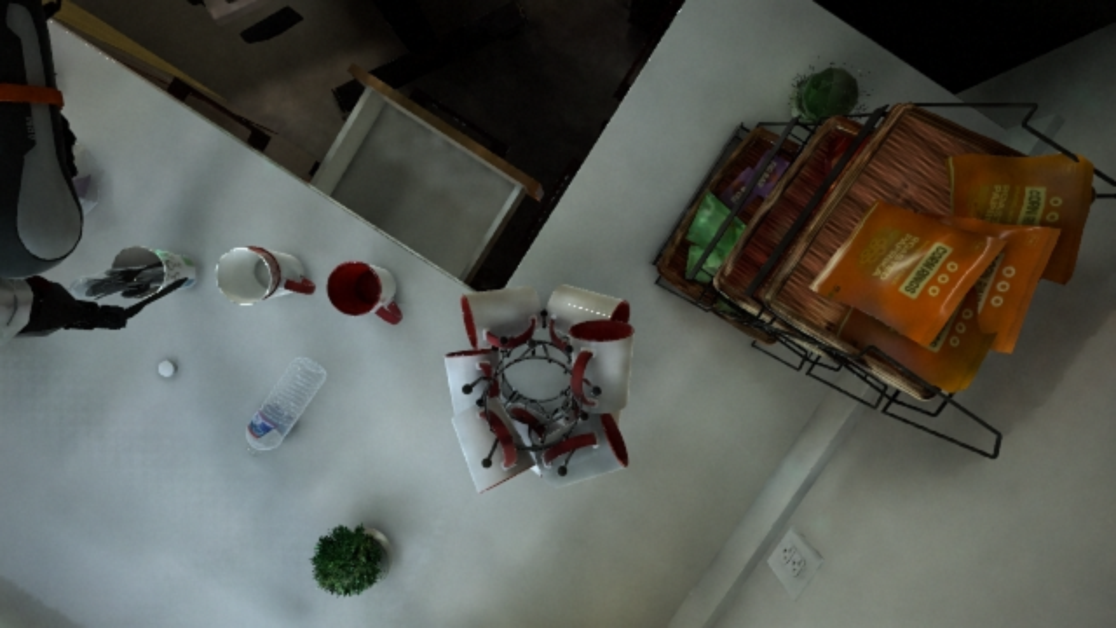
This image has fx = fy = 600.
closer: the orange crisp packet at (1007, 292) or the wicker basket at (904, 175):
orange crisp packet
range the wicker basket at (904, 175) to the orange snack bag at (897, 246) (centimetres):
11
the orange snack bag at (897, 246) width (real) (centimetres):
15
